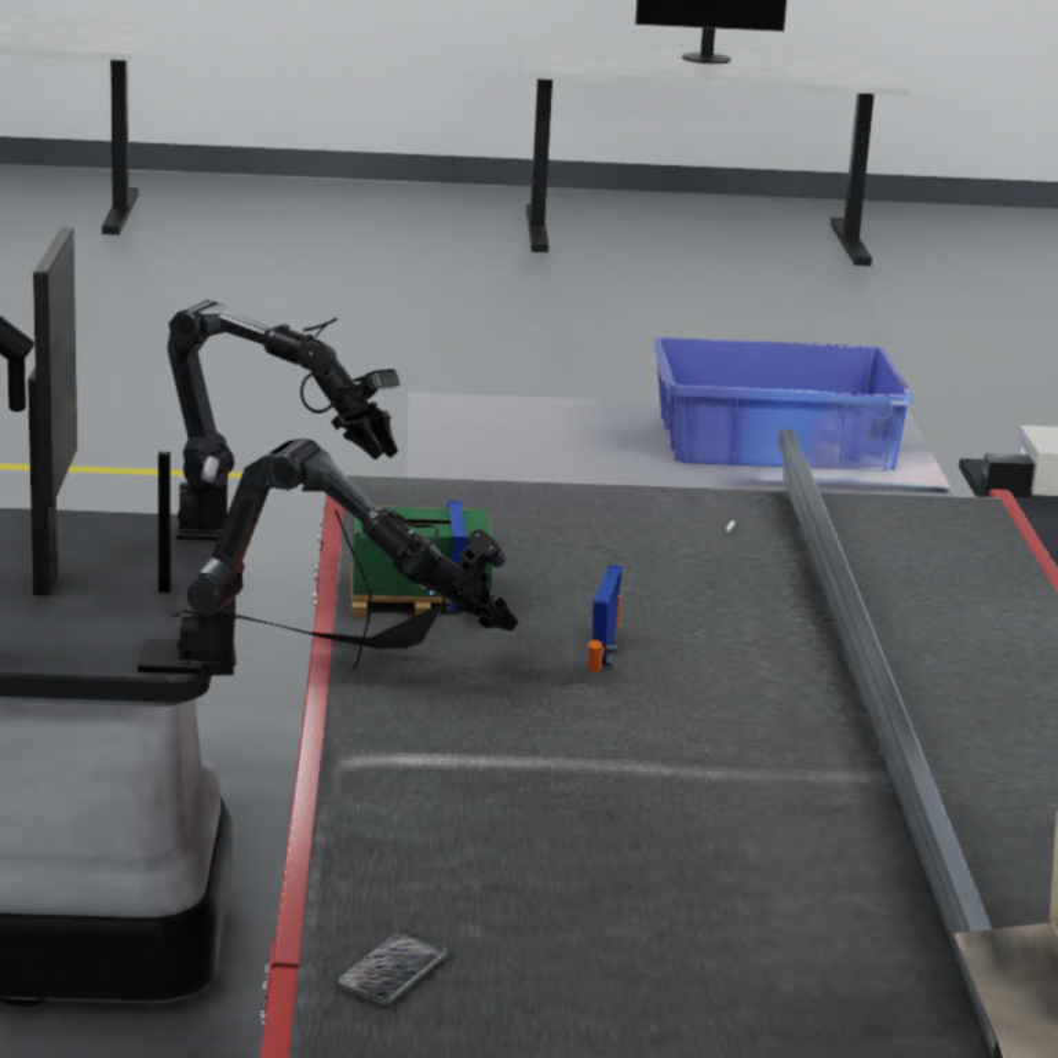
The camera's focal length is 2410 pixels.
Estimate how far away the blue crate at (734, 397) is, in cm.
549.3
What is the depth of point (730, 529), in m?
4.72
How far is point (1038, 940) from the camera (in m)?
2.90
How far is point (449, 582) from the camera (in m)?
3.94
